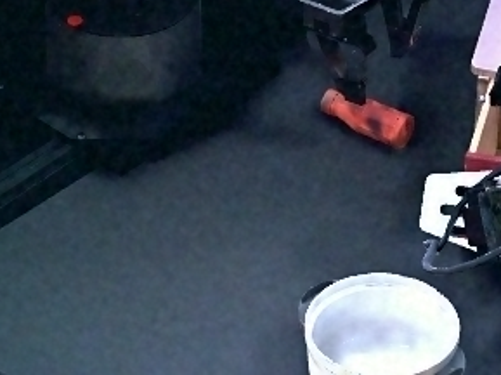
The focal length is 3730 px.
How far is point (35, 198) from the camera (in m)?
2.938
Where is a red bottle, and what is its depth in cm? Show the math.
Pixel: (389, 131)
Edges: (322, 96), (411, 135)
Size in the image = sqrt((411 - 322)^2 + (135 - 96)^2) = 97 px
Actual size ≈ 7.9 cm
Depth = focal length * actual size / size in the image = 3730 * 7.9 / 97 = 303.8 cm
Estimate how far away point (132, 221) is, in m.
2.917
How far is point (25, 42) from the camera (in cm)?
305.4
